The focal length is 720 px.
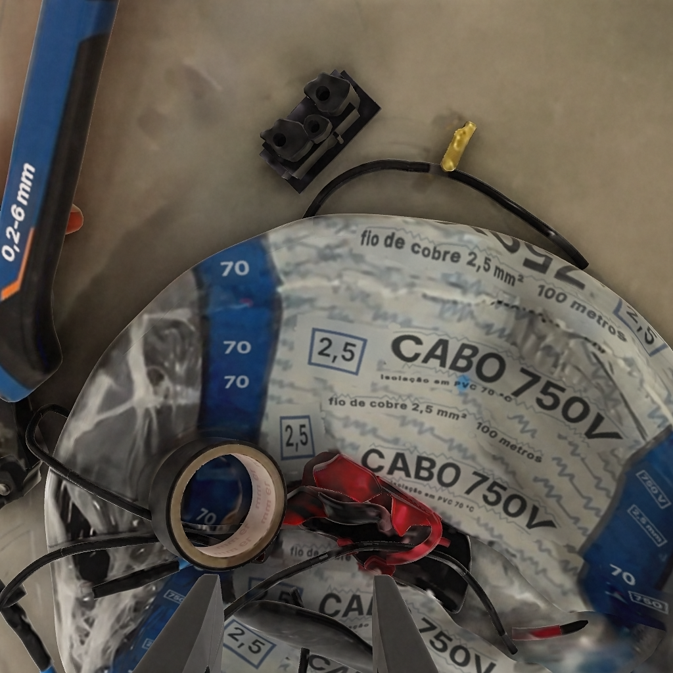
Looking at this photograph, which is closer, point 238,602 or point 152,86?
point 238,602

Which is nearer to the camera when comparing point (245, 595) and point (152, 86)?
point (245, 595)

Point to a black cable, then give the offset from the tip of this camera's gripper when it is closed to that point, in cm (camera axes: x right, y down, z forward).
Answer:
[552,236], offset (8.0, -8.2, 11.2)

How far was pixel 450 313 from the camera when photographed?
0.22 meters

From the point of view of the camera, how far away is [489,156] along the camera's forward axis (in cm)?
24.6

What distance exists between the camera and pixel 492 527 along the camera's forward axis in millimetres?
252

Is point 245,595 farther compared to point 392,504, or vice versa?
point 392,504

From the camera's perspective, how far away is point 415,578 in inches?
10.21

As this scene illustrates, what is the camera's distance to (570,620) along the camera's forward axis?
0.26 metres

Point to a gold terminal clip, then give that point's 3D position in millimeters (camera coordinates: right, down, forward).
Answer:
(451,165), at (38, -56, 237)

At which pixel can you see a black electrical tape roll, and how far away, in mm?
[169, 491], 216 mm

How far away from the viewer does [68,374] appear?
0.888 feet

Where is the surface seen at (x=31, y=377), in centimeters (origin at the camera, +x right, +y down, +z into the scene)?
(-10.1, 1.4, 23.9)

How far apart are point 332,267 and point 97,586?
5.04 inches

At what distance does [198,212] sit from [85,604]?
0.461 feet

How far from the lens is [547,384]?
22.9 cm

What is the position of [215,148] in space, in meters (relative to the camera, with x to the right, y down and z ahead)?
(-0.043, -0.066, 0.253)

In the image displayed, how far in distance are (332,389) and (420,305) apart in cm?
4.5

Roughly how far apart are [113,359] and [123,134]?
0.08 metres

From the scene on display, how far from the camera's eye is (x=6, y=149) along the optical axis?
259 mm

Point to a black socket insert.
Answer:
[346,103]
